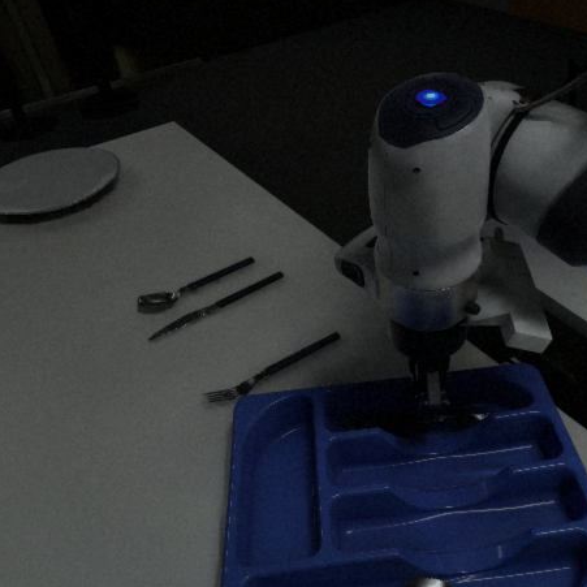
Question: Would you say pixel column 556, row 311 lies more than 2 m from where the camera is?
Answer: no

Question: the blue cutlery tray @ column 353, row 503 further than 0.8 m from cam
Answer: no

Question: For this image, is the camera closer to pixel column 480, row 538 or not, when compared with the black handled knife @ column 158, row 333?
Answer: yes

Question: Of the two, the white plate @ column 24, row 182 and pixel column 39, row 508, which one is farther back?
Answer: the white plate @ column 24, row 182

